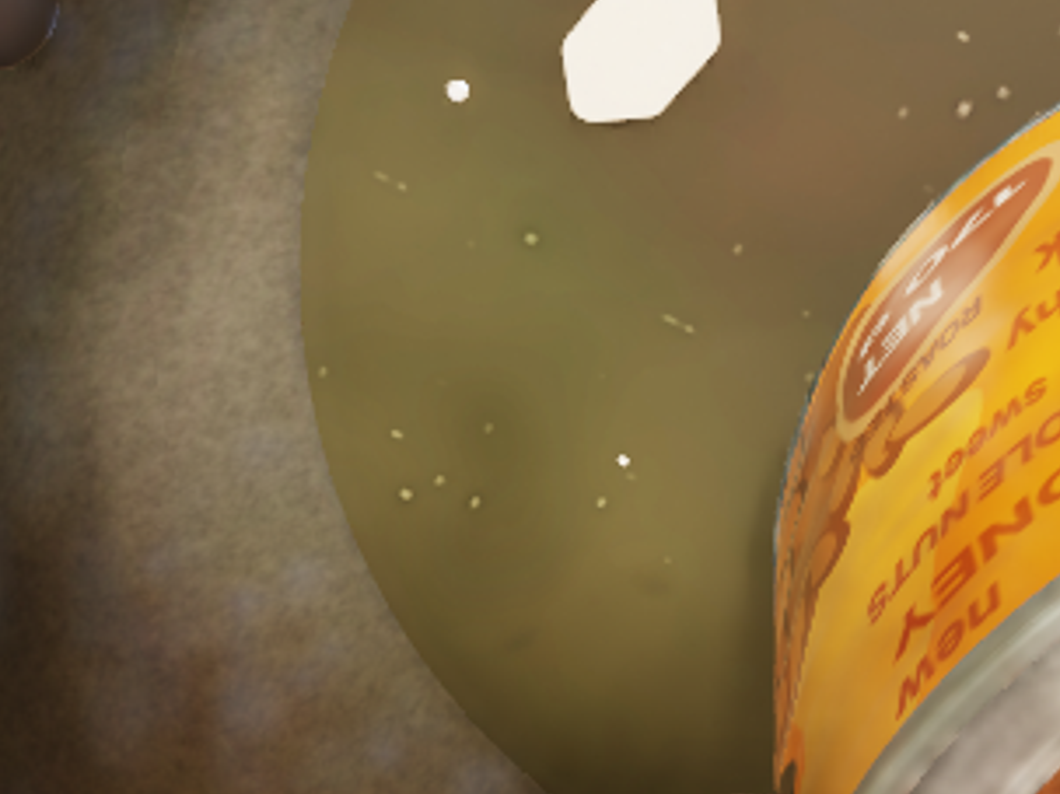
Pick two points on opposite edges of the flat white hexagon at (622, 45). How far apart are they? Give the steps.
Physical size ≈ 1.4 cm
Edges: (563, 45), (720, 45)
Size in pixels = 720 − 563 = 157 px
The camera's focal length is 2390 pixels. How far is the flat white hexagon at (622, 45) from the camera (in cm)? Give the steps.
Distance = focal length × physical size / size in pixels = 2390 × 1.4 / 157 = 21.3 cm
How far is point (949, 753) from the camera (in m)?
0.117
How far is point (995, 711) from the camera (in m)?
0.116
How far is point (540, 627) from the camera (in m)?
0.237
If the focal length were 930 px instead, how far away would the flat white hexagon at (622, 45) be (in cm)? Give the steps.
Distance = focal length × physical size / size in pixels = 930 × 1.4 / 157 = 8.3 cm
